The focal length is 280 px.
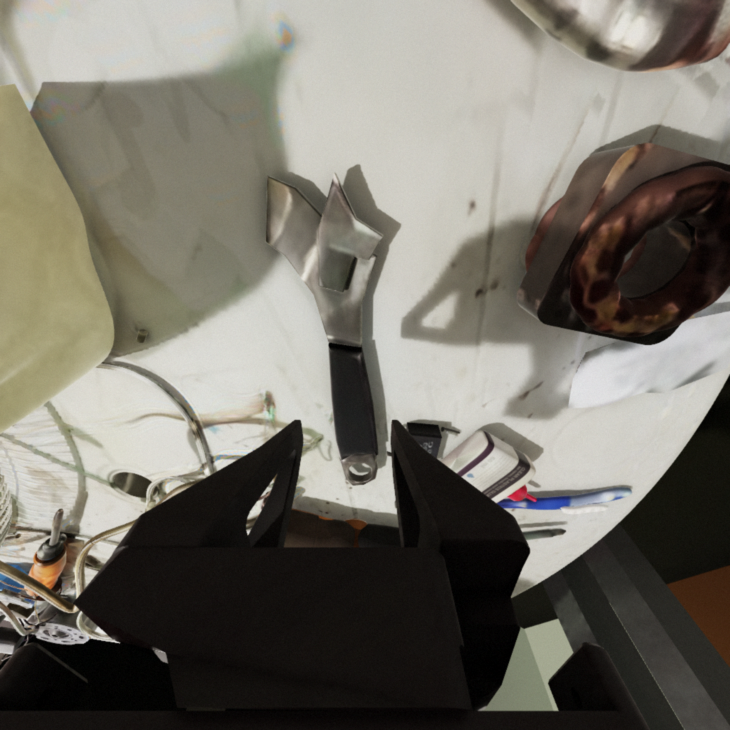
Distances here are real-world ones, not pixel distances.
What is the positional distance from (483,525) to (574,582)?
0.60m

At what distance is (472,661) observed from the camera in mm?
75

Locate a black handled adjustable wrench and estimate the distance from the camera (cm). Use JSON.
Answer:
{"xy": [342, 254], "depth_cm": 15.6}

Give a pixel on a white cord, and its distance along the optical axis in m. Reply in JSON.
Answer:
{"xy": [114, 367], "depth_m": 0.211}

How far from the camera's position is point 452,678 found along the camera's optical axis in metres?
0.04

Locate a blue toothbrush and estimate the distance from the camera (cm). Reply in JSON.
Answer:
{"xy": [568, 503], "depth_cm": 27.3}

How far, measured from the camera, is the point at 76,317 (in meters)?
0.16

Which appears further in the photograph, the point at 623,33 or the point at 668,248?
the point at 668,248

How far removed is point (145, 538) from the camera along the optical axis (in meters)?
0.06

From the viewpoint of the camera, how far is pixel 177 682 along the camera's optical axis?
0.141 ft

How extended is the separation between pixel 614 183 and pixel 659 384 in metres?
0.16

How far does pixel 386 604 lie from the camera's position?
51 millimetres

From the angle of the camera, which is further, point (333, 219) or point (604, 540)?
point (604, 540)

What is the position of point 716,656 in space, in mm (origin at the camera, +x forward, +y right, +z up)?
(335, 418, -347)

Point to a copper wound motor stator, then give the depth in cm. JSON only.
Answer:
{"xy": [584, 286], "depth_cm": 13.2}

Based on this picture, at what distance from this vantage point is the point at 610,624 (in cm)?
42.3

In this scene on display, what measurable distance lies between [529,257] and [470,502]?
151mm

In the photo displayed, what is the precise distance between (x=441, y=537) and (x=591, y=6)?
0.566ft

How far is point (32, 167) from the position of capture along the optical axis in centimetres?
13.1

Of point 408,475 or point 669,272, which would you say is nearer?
point 408,475

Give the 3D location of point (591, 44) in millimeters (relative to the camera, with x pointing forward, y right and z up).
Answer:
(101, 82, 115)
